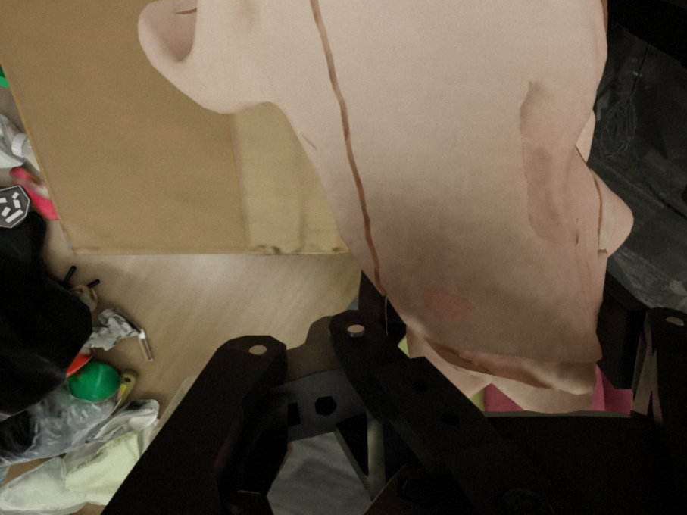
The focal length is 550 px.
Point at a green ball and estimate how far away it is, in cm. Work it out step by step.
Pixel: (85, 381)
Edge pixels: (78, 399), (110, 366)
Size in the image = sqrt((110 - 78)^2 + (399 - 366)^2) = 46 px
True size ≈ 6.4 cm
Distance = focal length * true size / size in the image = 550 * 6.4 / 46 = 76.5 cm
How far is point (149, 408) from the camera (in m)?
0.850
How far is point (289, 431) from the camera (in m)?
0.117
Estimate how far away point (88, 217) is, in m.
0.395
